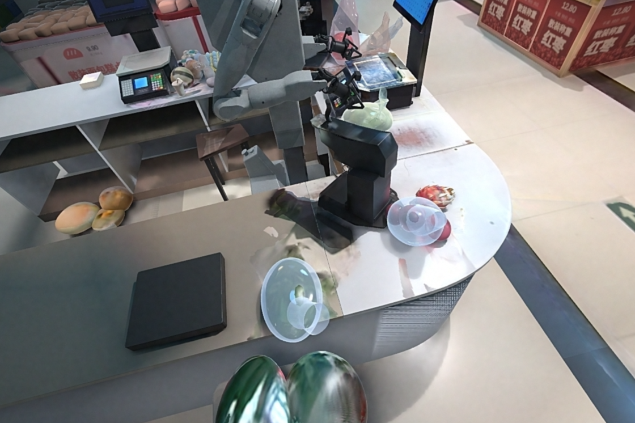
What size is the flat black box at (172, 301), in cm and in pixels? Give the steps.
Physical size ~ 32.8 cm
Edges: (131, 312), (225, 289)
Apparent size = sqrt((225 - 131)**2 + (312 - 289)**2) = 97 px
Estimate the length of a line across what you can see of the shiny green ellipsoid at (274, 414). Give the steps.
Physical size ~ 38.8 cm
Edges: (216, 414), (367, 414)
Apparent size = 367 - 216 = 151 px
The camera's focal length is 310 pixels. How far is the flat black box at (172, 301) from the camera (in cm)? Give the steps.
Depth = focal length * physical size / apparent size = 310 * 32.8 / 97 = 104.8 cm
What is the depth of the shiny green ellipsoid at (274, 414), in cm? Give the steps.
Depth = focal length * physical size / apparent size = 310 * 38.8 / 151 = 79.7 cm
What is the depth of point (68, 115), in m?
2.11
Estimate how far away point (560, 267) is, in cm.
185.7
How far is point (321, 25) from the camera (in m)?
2.06
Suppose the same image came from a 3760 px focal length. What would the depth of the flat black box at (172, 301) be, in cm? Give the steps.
Depth = focal length * physical size / apparent size = 3760 * 32.8 / 97 = 1271.4 cm
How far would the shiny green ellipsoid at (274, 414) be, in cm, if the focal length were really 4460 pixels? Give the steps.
Depth = focal length * physical size / apparent size = 4460 * 38.8 / 151 = 1146.0 cm
